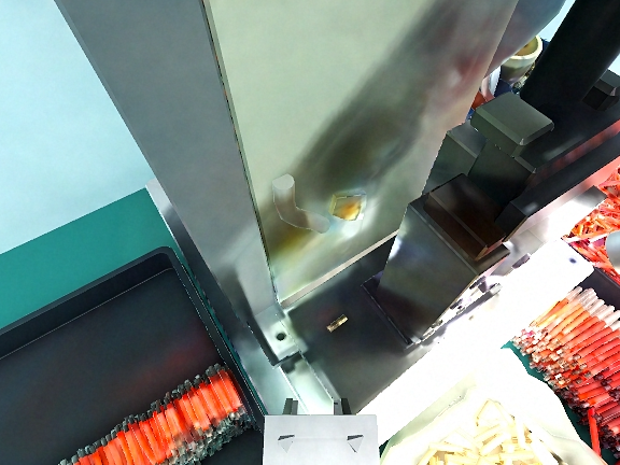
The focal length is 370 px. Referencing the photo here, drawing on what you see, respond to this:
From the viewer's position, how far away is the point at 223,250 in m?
0.18

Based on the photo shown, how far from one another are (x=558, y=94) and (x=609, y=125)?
0.02 meters

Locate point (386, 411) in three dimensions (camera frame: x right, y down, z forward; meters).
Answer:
(0.051, 0.119, 0.245)

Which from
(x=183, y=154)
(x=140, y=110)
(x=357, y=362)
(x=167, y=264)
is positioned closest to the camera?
(x=140, y=110)

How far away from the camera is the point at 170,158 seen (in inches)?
4.83

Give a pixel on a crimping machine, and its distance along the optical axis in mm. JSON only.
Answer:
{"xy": [354, 136], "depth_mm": 177}

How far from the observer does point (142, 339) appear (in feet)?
1.02

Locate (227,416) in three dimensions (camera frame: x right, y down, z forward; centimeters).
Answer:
(-5.5, 12.2, 24.5)

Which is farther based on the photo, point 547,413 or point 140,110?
point 547,413

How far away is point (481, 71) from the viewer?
20.0 cm

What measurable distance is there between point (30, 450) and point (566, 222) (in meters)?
0.38

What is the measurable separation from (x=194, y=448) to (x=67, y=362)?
0.476 ft

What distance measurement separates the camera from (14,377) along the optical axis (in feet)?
0.98

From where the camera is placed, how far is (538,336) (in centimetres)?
31.2

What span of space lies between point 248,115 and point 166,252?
228mm

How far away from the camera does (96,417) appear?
0.28 m

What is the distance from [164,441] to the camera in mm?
239

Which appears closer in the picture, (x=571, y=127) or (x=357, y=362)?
(x=571, y=127)
